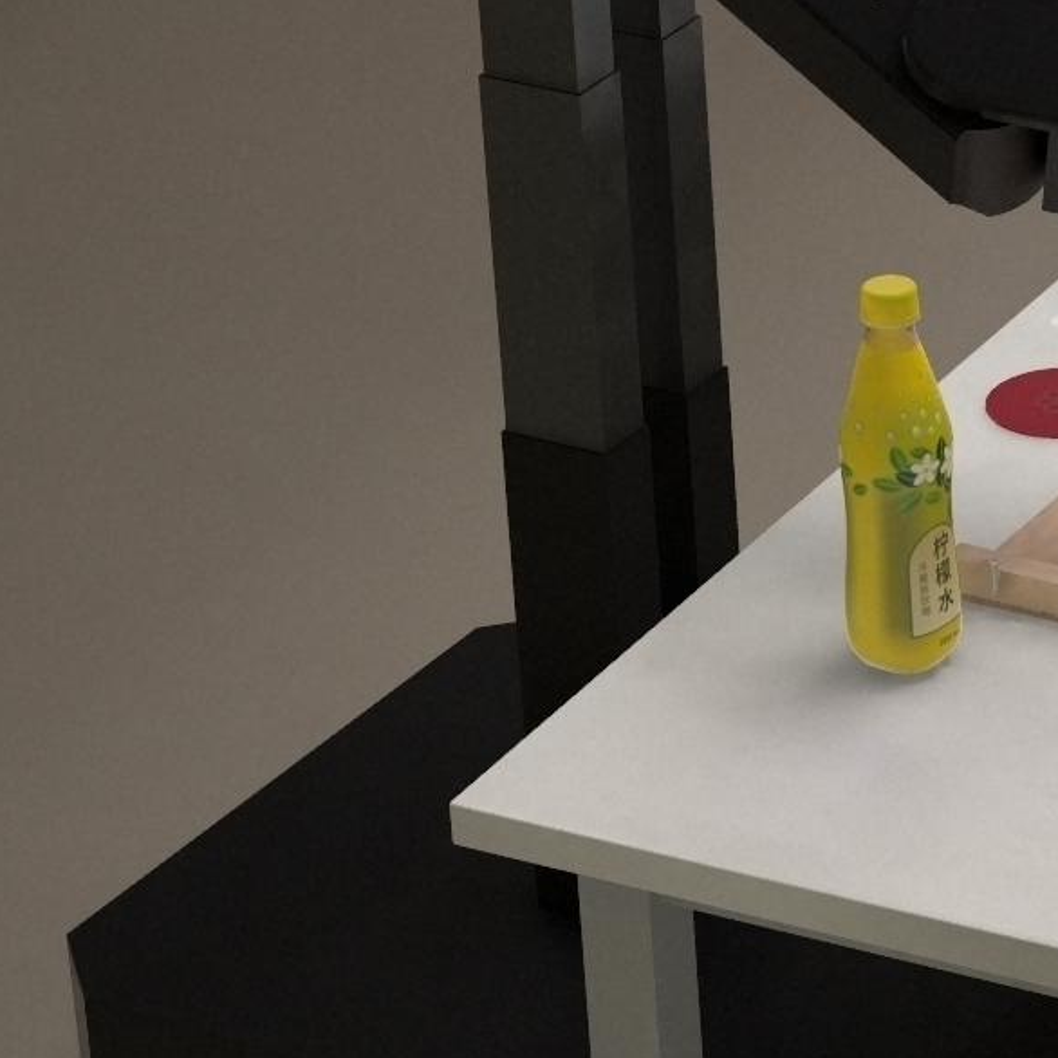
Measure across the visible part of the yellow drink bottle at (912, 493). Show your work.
True size ≈ 5.8 cm
Opposite edges: (844, 497), (951, 491)
Apparent size = √((951 − 844)² + (497 − 491)²) = 107 px
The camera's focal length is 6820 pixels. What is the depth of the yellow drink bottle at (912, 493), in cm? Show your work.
Distance from the camera = focal length × true size ÷ apparent size = 6820 × 5.8 ÷ 107 = 369.7 cm
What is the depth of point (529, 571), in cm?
436.6
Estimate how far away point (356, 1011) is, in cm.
438.4
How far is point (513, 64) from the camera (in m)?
4.203
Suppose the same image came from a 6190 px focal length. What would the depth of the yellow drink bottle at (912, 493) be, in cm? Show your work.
Distance from the camera = focal length × true size ÷ apparent size = 6190 × 5.8 ÷ 107 = 335.5 cm
